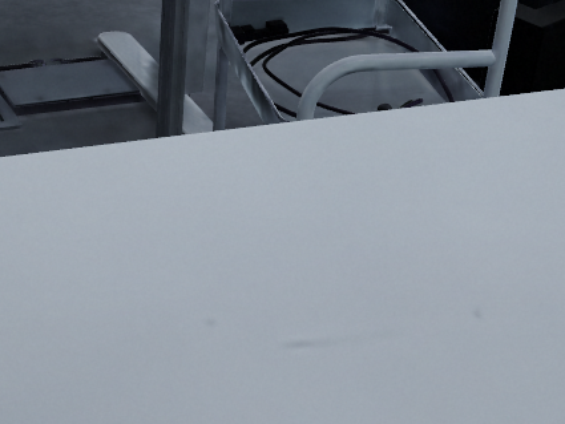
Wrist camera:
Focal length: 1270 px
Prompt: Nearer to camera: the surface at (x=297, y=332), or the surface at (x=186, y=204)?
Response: the surface at (x=297, y=332)

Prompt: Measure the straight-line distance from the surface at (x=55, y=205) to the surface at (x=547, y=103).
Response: approx. 24.0 centimeters

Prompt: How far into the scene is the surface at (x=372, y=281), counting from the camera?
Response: approx. 44.1 centimeters

